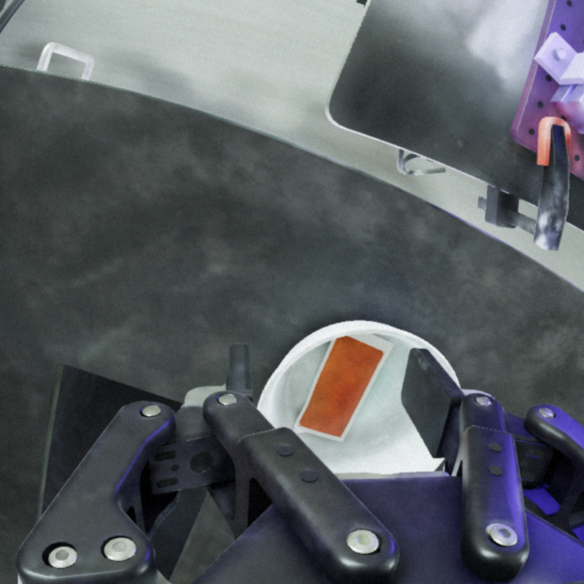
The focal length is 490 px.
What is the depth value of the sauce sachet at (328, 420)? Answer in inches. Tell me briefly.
12.1 in, roughly.

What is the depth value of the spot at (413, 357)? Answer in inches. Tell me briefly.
6.5 in, roughly.

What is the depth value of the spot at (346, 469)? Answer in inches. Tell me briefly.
11.9 in, roughly.

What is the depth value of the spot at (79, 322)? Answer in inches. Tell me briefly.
11.4 in, roughly.

